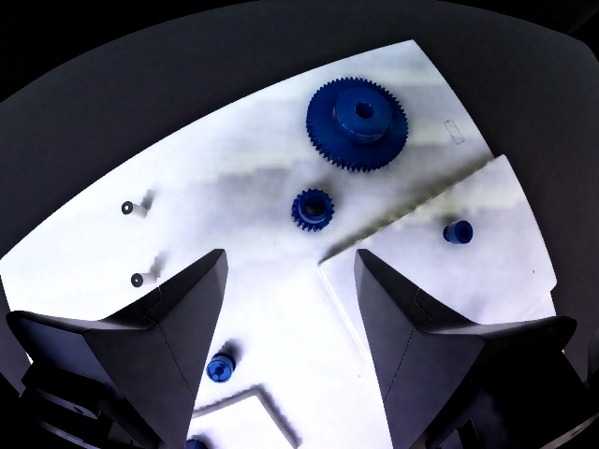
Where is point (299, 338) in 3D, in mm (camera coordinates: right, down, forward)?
(0, 63, 153)

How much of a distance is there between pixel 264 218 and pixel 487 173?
0.14 metres

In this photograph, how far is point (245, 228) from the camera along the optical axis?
0.523 ft

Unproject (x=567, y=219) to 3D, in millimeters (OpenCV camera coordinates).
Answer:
(239, -5, 181)

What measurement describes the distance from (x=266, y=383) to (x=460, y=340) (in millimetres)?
136

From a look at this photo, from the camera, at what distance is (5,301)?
0.15 meters

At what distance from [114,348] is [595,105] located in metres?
0.48

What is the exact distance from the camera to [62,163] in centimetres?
16.4

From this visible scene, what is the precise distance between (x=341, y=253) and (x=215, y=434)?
12.9cm

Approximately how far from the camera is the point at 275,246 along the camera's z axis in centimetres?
15.9

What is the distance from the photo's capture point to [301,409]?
0.482 ft

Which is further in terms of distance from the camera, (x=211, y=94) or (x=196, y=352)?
(x=211, y=94)

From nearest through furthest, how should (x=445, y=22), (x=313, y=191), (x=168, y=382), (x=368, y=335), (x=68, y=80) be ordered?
(x=168, y=382) < (x=368, y=335) < (x=313, y=191) < (x=68, y=80) < (x=445, y=22)

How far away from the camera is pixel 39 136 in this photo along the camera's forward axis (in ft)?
0.54

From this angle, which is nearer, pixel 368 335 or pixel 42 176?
pixel 368 335

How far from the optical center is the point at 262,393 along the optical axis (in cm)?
14.7

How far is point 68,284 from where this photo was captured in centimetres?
14.8
